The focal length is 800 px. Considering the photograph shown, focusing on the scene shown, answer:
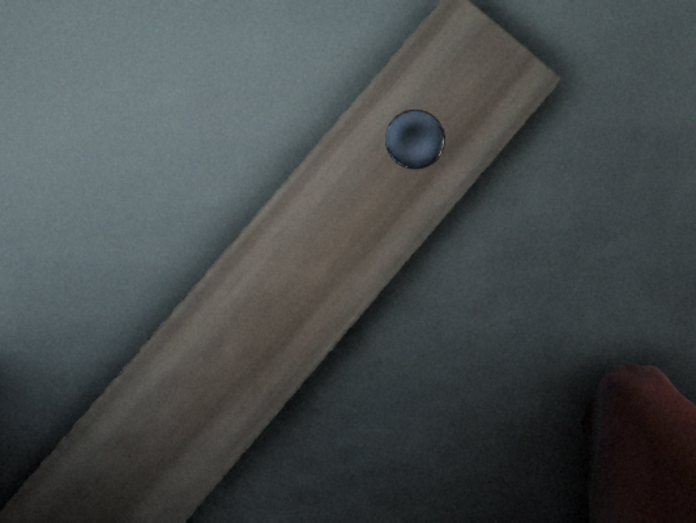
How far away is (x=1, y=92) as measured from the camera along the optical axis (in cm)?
10.8

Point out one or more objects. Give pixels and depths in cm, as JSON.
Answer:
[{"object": "wooden stick", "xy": [345, 200], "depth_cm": 10.0}]

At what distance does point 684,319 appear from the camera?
107 mm

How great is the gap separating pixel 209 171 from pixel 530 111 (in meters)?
0.043

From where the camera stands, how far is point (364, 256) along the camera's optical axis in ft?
0.327

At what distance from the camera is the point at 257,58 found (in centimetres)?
10.8

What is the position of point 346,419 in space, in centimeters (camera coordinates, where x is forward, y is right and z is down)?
(10.6, 0.0, 2.1)

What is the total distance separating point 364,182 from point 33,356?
0.050m

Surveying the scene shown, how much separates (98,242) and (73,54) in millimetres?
26

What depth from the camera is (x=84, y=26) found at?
0.356 feet

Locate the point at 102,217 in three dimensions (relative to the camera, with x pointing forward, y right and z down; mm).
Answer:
(107, -33, -6)

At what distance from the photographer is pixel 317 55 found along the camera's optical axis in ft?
0.355

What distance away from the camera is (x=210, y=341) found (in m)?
0.099

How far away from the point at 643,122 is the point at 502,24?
0.023 meters

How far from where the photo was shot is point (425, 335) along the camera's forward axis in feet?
0.351
